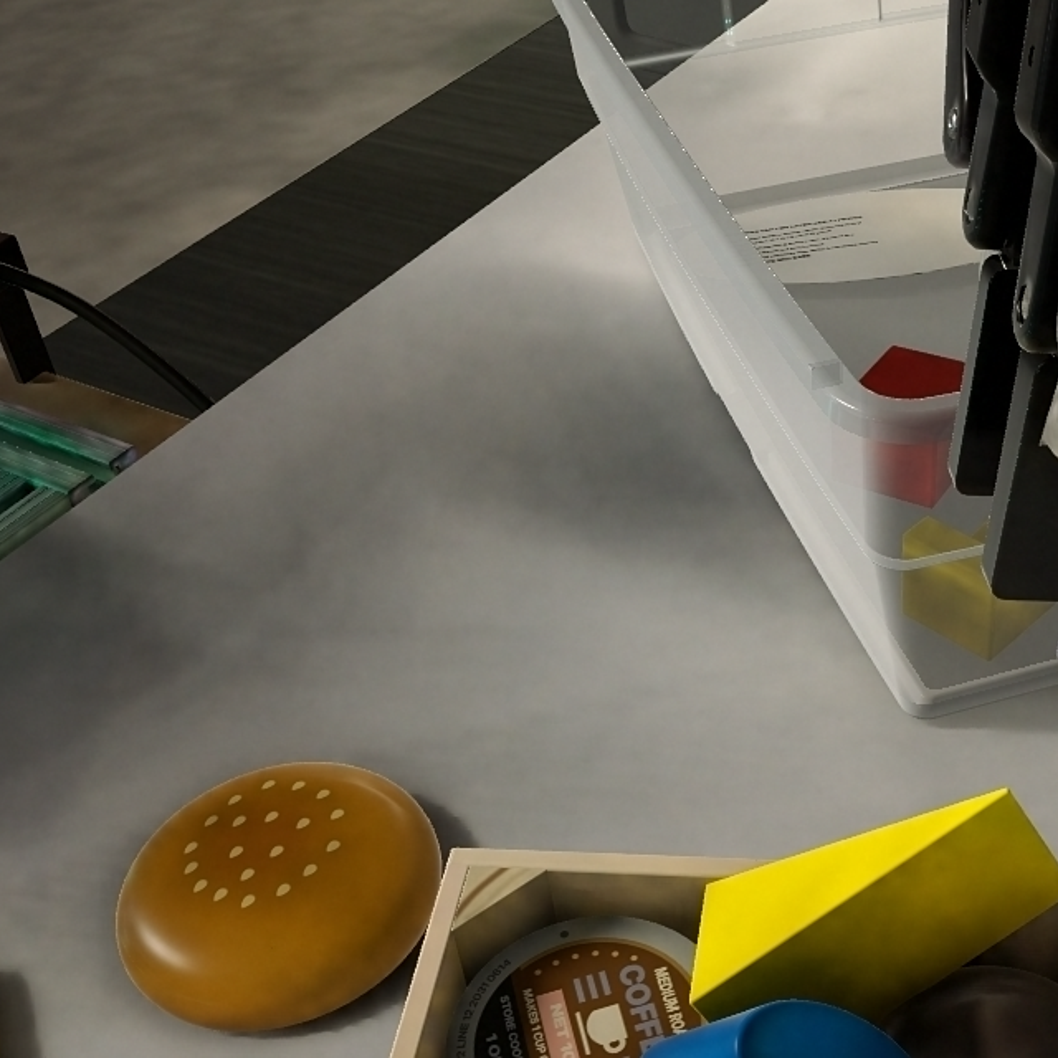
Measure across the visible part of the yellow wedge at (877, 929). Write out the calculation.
Real size: about 3.1 cm
Endpoints: (848, 839), (901, 1003)
Size in the image = sqrt((901 - 848)^2 + (1003 - 839)^2) = 172 px
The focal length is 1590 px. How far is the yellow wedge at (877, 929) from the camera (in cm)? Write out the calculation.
Distance from the camera = focal length * real size / size in the image = 1590 * 3.1 / 172 = 28.7 cm
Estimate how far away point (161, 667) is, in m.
0.426
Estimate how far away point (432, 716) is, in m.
0.407
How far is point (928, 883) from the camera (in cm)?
26.8
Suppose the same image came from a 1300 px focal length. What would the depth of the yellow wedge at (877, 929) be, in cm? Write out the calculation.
Distance from the camera = focal length * real size / size in the image = 1300 * 3.1 / 172 = 23.4 cm
